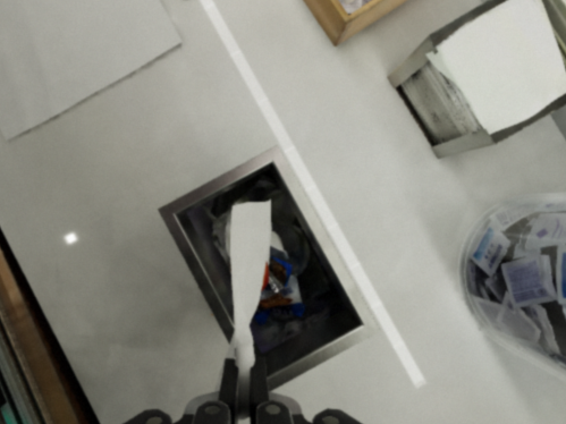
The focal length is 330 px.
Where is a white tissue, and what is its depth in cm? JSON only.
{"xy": [259, 231], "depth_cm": 26.2}
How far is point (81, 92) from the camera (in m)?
0.47
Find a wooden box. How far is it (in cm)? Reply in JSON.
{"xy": [358, 8], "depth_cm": 41.7}
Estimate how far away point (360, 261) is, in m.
0.46
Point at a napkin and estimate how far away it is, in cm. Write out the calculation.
Pixel: (482, 64)
Edges: (478, 18), (540, 111)
Apparent size = √((540 − 478)² + (111 − 18)²) = 112 px
Actual size ≈ 12.0 cm
Distance = focal length × actual size ÷ apparent size = 330 × 12.0 ÷ 112 = 35.4 cm
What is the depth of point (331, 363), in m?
0.45
